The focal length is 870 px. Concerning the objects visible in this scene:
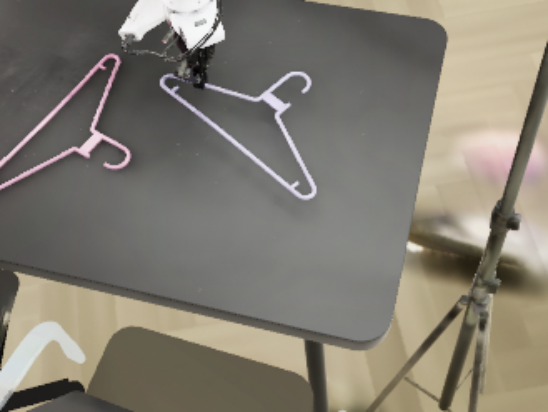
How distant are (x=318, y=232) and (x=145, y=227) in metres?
0.30

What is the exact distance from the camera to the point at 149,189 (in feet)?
5.03

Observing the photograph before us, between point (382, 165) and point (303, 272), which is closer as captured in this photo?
point (303, 272)

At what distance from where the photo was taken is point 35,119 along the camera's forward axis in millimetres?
1627

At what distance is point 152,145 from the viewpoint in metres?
1.58

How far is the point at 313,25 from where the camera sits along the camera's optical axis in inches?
68.02

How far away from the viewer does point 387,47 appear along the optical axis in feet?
5.55

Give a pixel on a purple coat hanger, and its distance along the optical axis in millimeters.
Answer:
(270, 102), 1579 millimeters

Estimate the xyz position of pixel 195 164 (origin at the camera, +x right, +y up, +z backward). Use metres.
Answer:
(-0.140, 0.075, -1.559)

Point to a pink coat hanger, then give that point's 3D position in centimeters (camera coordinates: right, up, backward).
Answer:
(94, 137), at (-33.1, 12.6, -159.2)

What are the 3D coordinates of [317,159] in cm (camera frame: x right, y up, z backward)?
(7.7, 8.3, -155.6)

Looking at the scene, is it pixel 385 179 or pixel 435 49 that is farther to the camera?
pixel 435 49

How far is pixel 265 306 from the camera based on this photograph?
140.6 cm

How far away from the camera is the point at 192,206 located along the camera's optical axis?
1512mm

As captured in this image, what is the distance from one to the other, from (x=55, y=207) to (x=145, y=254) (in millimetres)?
194

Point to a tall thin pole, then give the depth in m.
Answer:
[480, 307], 1.419 m

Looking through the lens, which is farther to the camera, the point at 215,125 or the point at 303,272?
the point at 215,125

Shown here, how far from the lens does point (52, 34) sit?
1743 mm

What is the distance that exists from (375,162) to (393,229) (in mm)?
138

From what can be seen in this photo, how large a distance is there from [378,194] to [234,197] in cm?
25.0
